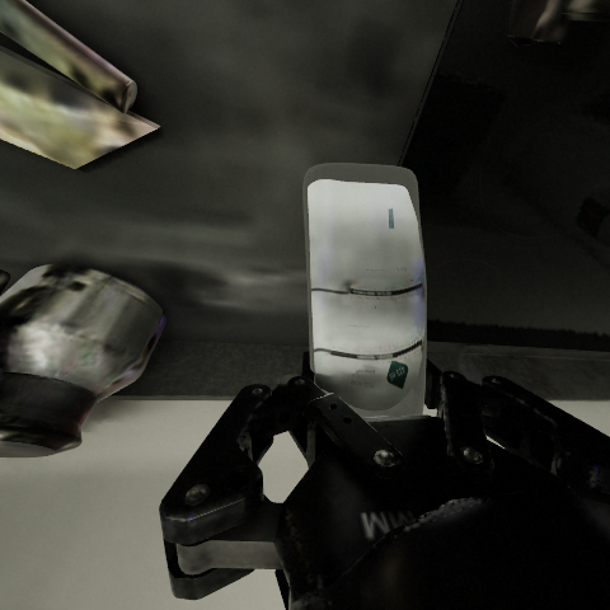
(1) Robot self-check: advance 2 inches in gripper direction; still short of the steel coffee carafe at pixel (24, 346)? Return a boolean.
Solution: true
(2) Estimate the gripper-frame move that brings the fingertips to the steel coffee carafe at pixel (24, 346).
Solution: left 12.5 inches, down 0.7 inches, forward 4.0 inches
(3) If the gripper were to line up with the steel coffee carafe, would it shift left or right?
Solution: left
